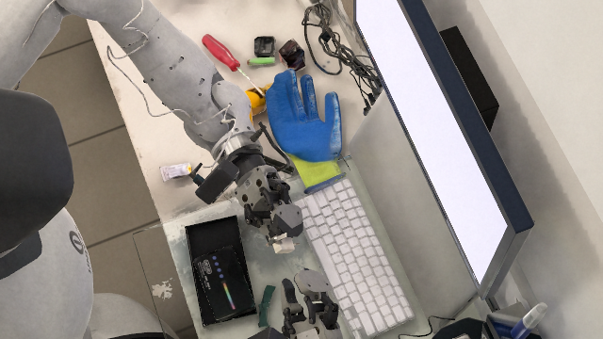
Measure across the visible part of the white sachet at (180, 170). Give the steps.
Real size: about 5.7 cm
Edge pixels: (161, 174), (191, 168)
Size in the image = sqrt((191 - 161)^2 + (174 - 168)^2) = 31 px
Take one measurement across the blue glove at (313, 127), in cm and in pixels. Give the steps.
Real size: about 13.0 cm
Edge pixels: (273, 136), (341, 122)
Size in the image = sqrt((341 - 273)^2 + (136 - 122)^2) = 69 px
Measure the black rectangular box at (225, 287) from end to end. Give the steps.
Real size: about 12.4 cm
Edge pixels: (212, 251), (236, 316)
Size in the image = sqrt((236 - 212)^2 + (316 - 251)^2) = 69 px
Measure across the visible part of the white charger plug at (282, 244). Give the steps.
Real size: about 3.7 cm
Edge pixels: (273, 236), (291, 251)
Size in the image = sqrt((291 - 273)^2 + (251 - 236)^2) = 23 px
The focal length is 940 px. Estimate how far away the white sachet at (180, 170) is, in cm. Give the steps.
Distance = focal length * real size / size in the image = 940 * 5.7 / 31 = 172.8 cm
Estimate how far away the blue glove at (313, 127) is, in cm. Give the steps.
Distance = focal length * real size / size in the image = 940 * 13.0 / 69 = 177.1 cm
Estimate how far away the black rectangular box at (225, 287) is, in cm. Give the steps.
Distance = focal length * real size / size in the image = 940 * 12.4 / 69 = 168.9 cm
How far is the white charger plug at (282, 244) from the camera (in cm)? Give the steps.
Distance = focal length * real size / size in the image = 940 * 3.7 / 23 = 151.2 cm
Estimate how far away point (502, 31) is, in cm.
109.6
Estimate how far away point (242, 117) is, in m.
1.508
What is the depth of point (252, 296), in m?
1.616
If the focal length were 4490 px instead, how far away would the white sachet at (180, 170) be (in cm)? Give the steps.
Distance = focal length * real size / size in the image = 4490 * 5.7 / 31 = 825.6 cm
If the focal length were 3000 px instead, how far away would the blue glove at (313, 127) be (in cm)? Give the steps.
Distance = focal length * real size / size in the image = 3000 * 13.0 / 69 = 565.2 cm
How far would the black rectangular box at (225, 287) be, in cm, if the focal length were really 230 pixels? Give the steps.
Distance = focal length * real size / size in the image = 230 * 12.4 / 69 = 41.3 cm
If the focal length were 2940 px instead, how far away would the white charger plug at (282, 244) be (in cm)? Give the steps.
Distance = focal length * real size / size in the image = 2940 * 3.7 / 23 = 473.0 cm
